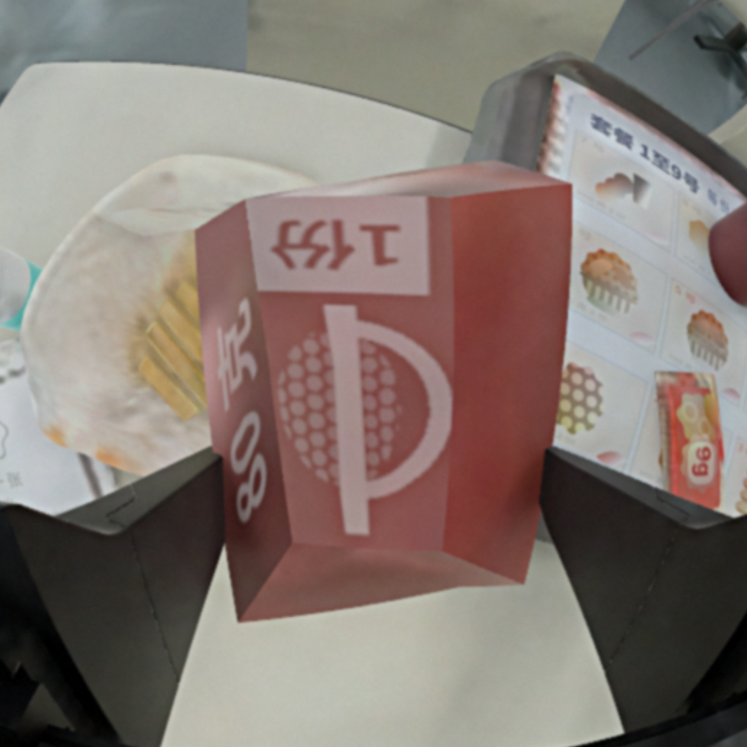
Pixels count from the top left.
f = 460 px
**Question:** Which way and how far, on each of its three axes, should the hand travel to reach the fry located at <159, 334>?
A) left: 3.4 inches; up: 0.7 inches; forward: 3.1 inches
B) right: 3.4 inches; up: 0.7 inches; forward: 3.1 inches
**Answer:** A

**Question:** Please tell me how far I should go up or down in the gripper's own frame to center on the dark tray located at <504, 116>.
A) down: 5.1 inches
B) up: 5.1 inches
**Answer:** B

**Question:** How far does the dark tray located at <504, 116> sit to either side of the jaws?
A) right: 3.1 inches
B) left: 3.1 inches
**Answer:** A

